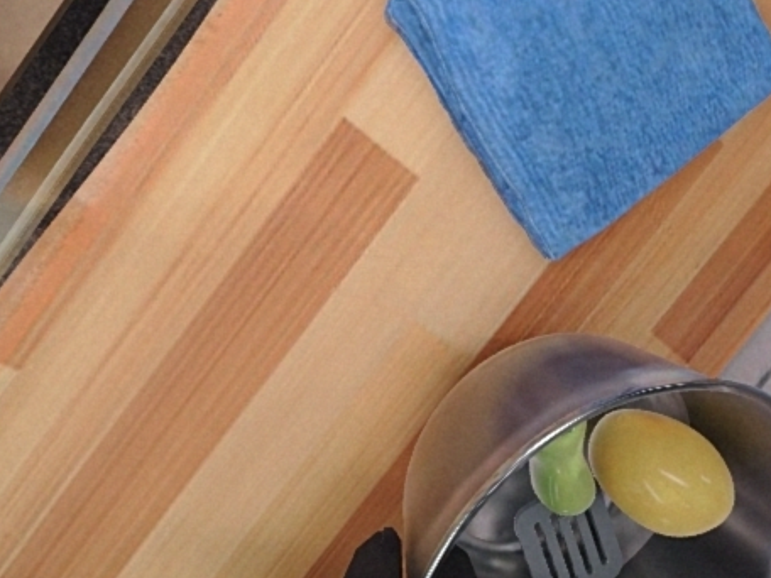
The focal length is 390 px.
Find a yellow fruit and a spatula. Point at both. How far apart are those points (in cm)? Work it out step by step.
Yellow fruit: pixel (663, 484), depth ≈ 11.0 cm
Spatula: pixel (568, 468), depth ≈ 10.9 cm
Offset in the image plane ≈ 2.8 cm
Depth offset = 11.0 − 10.9 = 0.1 cm
Total distance = √(offset in the image plane² + depth offset²) = √(2.8² + 0.1²) = 2.8 cm
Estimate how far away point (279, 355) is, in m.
0.13
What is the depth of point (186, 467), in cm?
13.2
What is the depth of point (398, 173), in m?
0.13
